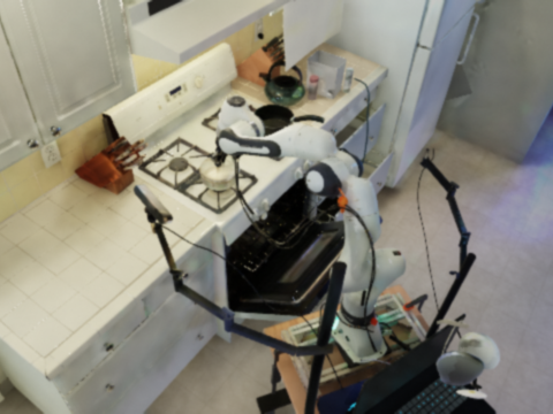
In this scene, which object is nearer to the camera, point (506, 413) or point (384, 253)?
point (384, 253)

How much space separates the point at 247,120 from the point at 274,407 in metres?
1.332

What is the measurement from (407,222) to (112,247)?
2.033m

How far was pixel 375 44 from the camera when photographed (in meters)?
2.819

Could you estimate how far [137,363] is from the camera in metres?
2.015

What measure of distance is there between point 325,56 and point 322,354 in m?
1.731

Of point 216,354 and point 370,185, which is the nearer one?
point 370,185

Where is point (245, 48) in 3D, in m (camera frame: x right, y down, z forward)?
(-0.163, -0.852, 2.750)

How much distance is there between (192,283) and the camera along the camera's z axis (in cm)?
209.6

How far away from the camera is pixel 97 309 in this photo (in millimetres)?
1697

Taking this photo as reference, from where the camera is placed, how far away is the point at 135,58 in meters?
2.116

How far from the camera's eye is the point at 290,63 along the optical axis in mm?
2414

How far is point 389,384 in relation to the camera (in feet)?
4.585

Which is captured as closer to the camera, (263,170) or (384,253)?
(384,253)

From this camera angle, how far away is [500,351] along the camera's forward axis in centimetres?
268.4

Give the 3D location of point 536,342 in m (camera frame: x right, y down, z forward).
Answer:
(1.410, 0.735, 2.733)

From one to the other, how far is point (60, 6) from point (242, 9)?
660mm
